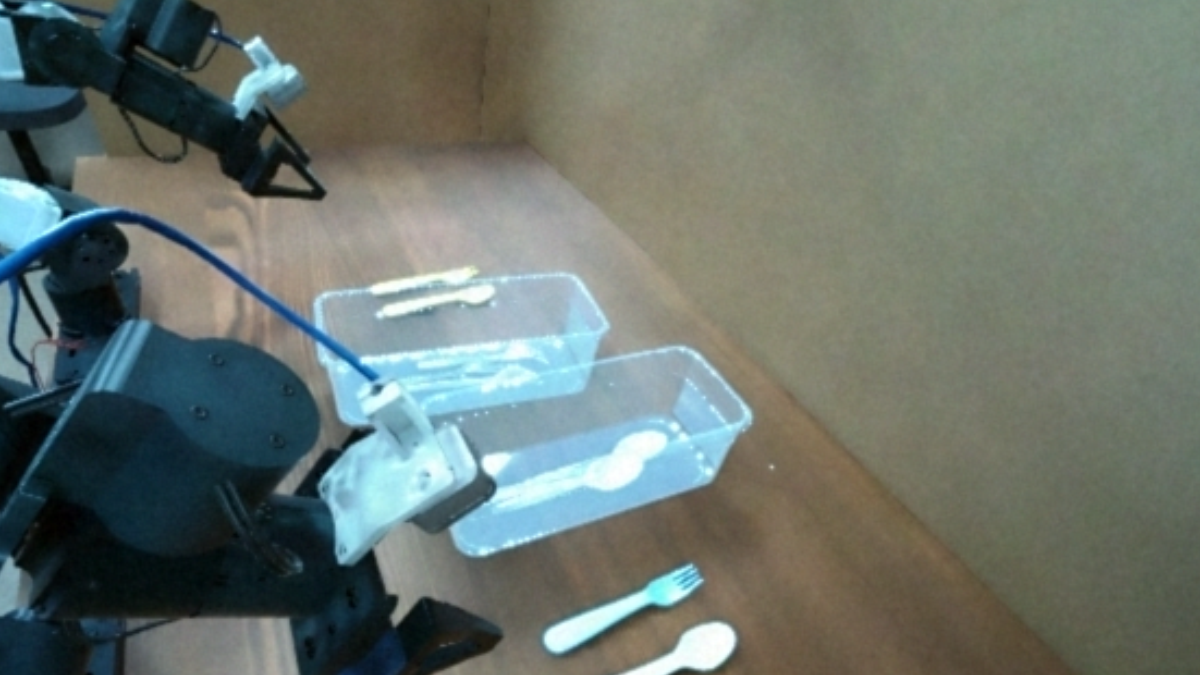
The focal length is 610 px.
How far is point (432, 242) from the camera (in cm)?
99.2
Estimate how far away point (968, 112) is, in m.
0.541
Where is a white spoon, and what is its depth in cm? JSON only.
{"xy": [708, 643], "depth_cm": 52.7}
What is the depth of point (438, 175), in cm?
118.9
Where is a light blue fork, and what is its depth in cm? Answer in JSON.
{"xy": [571, 632], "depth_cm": 51.6}
